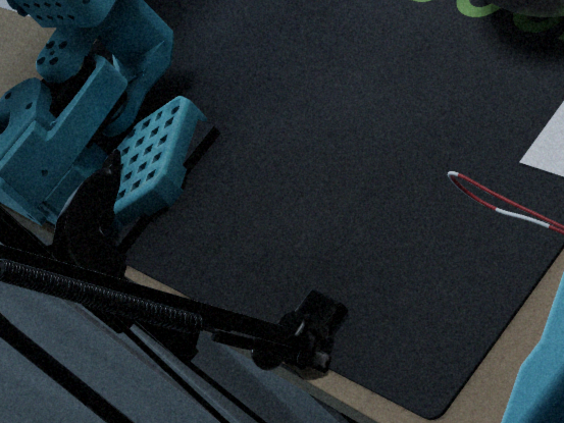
Distance of the black cord at pixel (116, 417) from the lens in cm?

63.4 cm.

From this vantage point, how far off is the surface at (148, 66) in cm?

105.8 cm.

So how far away from us is the surface at (418, 161) in this picture in cm?

94.4 cm.

Depth estimate for the surface at (233, 321), please. Give it in cm.

87.8 cm.

Q: distance between the black cord at pixel (116, 417) and the surface at (486, 69) in cm?

37.4 cm.

How far is the surface at (206, 34) from me, looking through this camera in cm?

110.2 cm.

Please report the distance between the lens and the surface at (137, 118). Give it in cm.

108.1 cm.

Camera distance of the surface at (474, 68) in cm?

96.0 cm.

